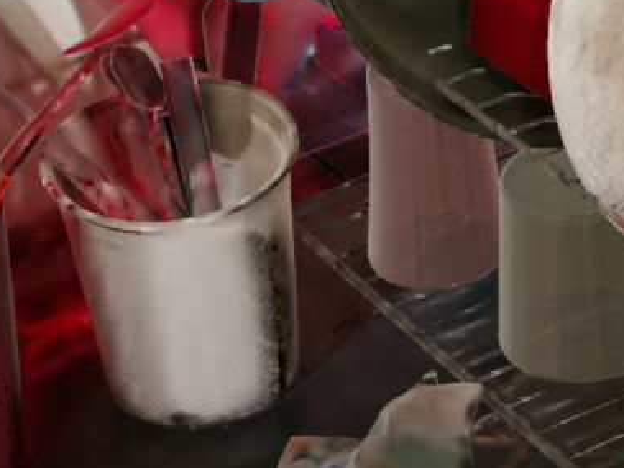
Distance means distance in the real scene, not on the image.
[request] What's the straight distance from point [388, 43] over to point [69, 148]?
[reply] 0.20 m
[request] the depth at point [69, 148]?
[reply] 2.98 m
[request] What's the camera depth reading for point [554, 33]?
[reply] 2.73 m
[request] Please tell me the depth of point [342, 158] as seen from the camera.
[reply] 3.12 m
